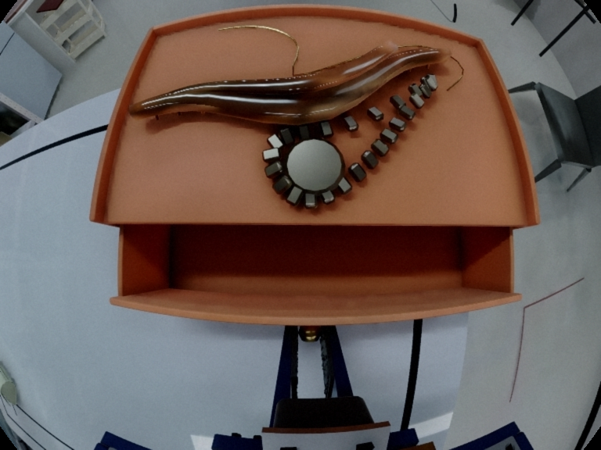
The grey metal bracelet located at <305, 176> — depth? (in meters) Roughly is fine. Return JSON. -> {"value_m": 0.10}
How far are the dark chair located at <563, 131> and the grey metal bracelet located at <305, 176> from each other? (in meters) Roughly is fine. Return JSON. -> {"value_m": 1.45}
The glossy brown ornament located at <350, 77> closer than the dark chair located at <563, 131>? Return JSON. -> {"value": true}
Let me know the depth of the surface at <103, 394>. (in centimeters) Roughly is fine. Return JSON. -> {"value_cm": 16}
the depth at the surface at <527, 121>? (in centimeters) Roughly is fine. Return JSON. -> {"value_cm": 106}
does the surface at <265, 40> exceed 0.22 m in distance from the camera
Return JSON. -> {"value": false}
